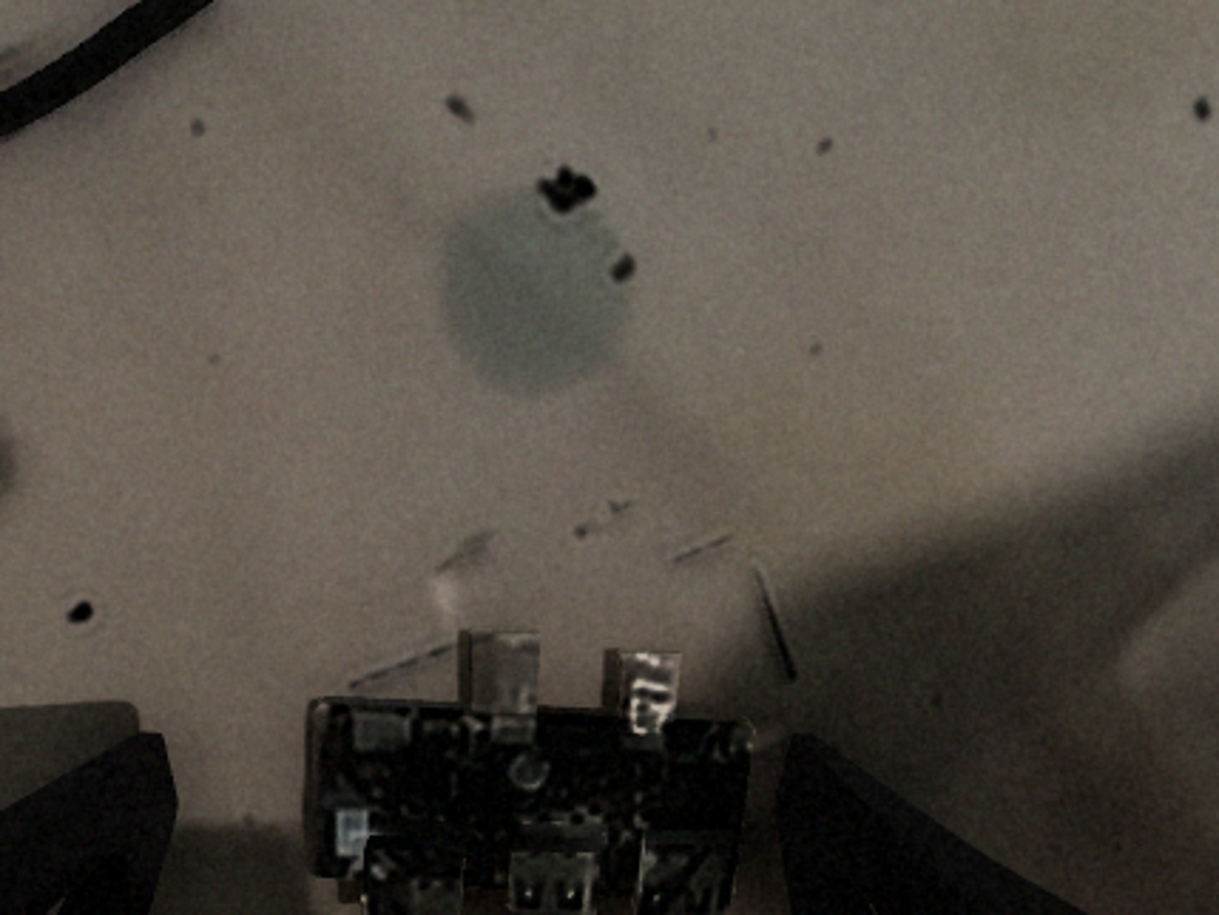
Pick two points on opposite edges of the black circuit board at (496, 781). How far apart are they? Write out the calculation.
Real size ~ 6.4 cm
Opposite edges: (312, 781), (747, 781)
Apparent size = 747 - 312 = 435 px
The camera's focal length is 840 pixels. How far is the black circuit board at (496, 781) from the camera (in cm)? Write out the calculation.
Depth = focal length * real size / apparent size = 840 * 6.4 / 435 = 12.4 cm
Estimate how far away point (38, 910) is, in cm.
8.3
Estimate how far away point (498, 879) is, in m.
0.126
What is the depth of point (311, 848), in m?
0.125
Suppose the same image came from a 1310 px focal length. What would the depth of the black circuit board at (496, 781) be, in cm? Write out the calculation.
Depth = focal length * real size / apparent size = 1310 * 6.4 / 435 = 19.3 cm
